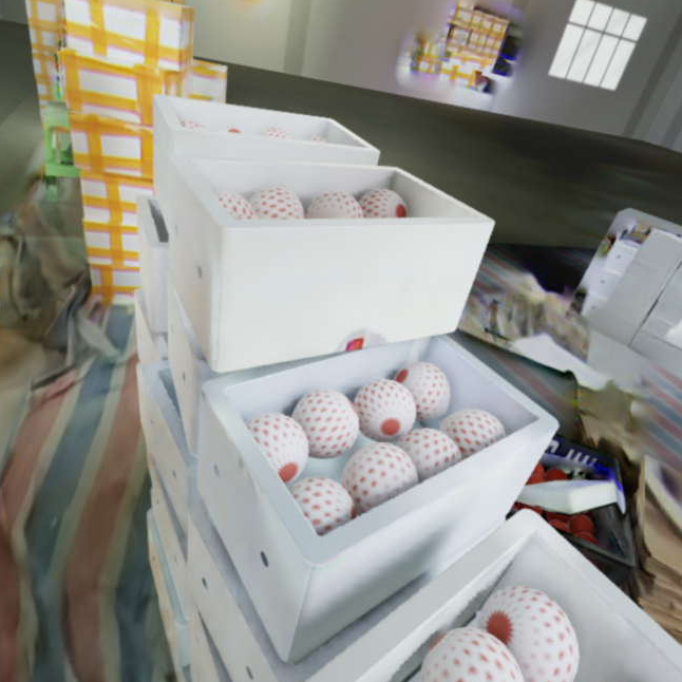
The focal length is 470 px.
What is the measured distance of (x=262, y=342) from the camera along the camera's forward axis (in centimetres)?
47.7

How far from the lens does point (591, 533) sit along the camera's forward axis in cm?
121.1

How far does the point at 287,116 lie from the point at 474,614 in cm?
82.3

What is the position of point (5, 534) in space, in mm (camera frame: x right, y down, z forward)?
(-745, 427, 1064)

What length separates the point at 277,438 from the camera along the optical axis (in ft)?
1.499

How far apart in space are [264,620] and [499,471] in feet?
0.870

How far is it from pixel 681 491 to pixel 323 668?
1.494 metres

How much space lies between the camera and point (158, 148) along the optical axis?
72.8cm

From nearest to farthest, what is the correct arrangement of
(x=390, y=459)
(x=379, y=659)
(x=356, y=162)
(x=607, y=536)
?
(x=379, y=659)
(x=390, y=459)
(x=356, y=162)
(x=607, y=536)

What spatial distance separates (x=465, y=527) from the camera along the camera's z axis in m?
0.517

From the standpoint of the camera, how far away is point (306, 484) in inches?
16.85

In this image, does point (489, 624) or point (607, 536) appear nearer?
point (489, 624)

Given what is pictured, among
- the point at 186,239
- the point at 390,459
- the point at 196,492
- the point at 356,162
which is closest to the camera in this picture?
the point at 390,459

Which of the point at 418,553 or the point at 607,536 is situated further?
the point at 607,536

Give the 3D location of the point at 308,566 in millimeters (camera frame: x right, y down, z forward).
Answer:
(-23, 161, 344)

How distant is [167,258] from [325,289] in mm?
349

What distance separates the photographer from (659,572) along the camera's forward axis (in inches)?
46.00

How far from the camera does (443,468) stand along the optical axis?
48.6 cm

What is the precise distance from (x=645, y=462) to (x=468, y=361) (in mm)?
1207

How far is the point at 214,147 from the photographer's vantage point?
648 millimetres

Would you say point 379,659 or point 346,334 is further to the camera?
point 346,334

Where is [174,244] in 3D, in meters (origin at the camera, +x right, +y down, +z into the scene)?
(-0.198, -0.116, 0.551)

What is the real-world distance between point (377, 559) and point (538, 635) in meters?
0.131
